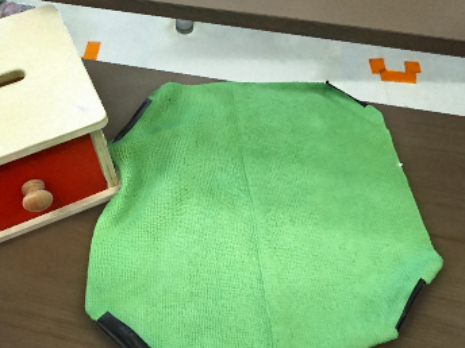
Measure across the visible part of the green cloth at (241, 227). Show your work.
Actual span ≈ 29.1 cm
Edges: (93, 231), (424, 224)
Span in pixels = √((424 − 93)² + (231 − 224)²) = 331 px
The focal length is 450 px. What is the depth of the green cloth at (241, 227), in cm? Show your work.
Distance = focal length × actual span / span in pixels = 450 × 29.1 / 331 = 39.6 cm
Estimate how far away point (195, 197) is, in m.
0.421
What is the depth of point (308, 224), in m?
0.400
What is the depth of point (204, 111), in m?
0.472
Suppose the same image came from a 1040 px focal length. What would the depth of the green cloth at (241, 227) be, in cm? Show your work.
Distance = focal length × actual span / span in pixels = 1040 × 29.1 / 331 = 91.4 cm
